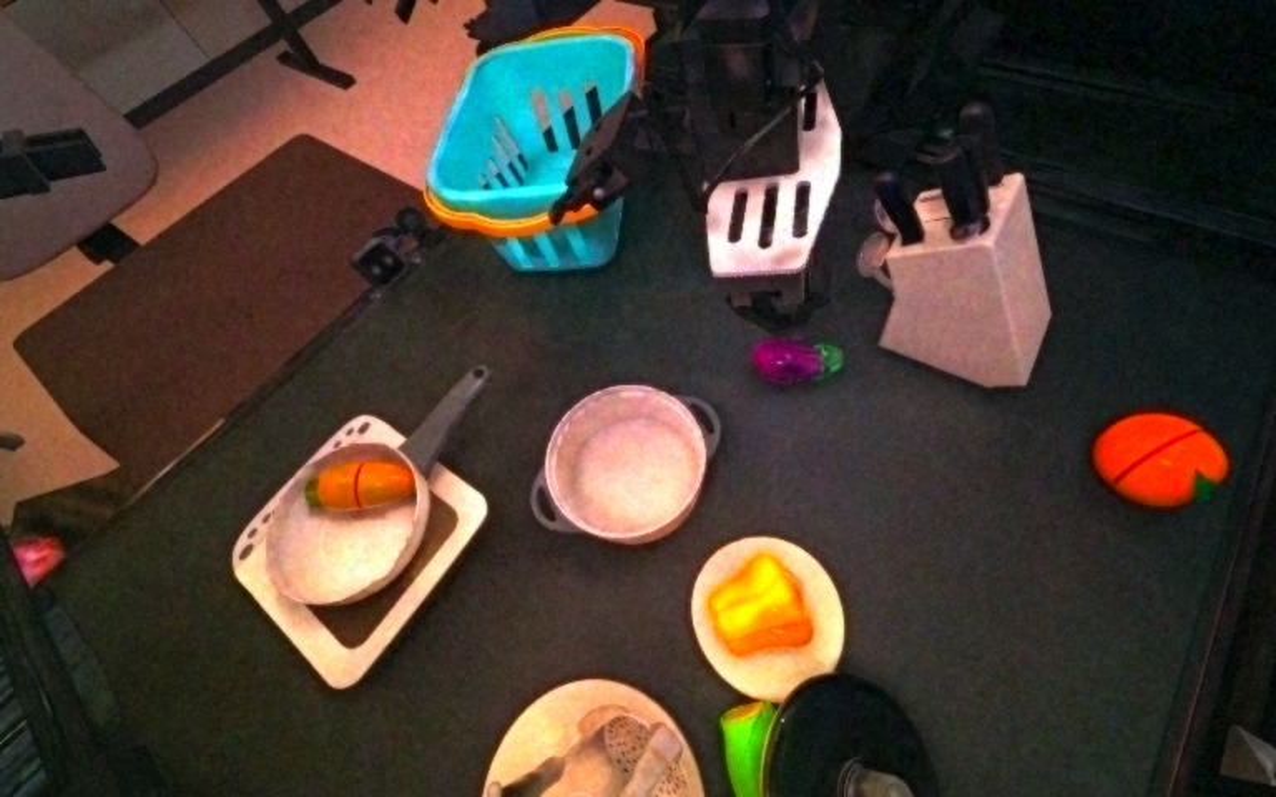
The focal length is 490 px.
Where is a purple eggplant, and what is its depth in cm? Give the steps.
Pixel: (780, 367)
Endpoints: (753, 362), (842, 362)
Size in pixels = 842 − 753 = 89 px
Real size ≈ 7.1 cm
Depth = focal length × real size ÷ size in pixels = 490 × 7.1 ÷ 89 = 39.1 cm
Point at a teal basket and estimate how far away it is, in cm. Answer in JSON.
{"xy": [447, 178], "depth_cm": 44.6}
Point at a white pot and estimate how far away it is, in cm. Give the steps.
Pixel: (647, 452)
Endpoints: (598, 537), (654, 388)
Size in pixels = √((654 − 598)² + (537 − 388)²) = 159 px
Real size ≈ 11.9 cm
Depth = focal length × real size ÷ size in pixels = 490 × 11.9 ÷ 159 = 36.7 cm
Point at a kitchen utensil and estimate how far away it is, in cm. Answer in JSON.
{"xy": [652, 759], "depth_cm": 23.2}
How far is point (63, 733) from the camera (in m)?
0.354
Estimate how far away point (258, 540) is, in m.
0.392
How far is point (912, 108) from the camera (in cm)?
49.2
